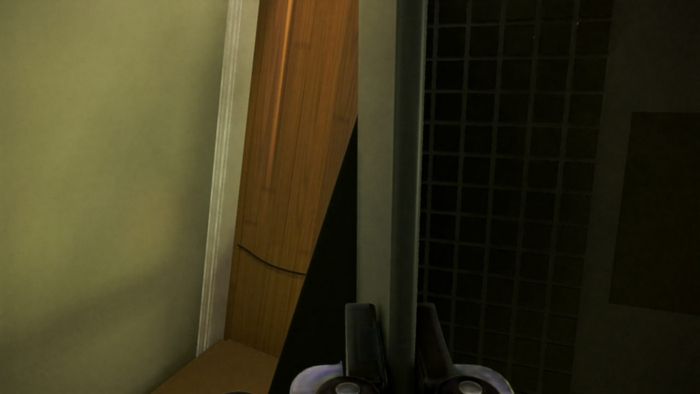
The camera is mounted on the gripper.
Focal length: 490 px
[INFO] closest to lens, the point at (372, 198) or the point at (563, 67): the point at (372, 198)
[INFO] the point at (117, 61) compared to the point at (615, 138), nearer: the point at (615, 138)
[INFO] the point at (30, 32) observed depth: 33 inches
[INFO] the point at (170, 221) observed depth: 52 inches
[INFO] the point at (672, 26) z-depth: 10 inches
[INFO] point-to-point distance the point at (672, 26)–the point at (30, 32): 37 inches
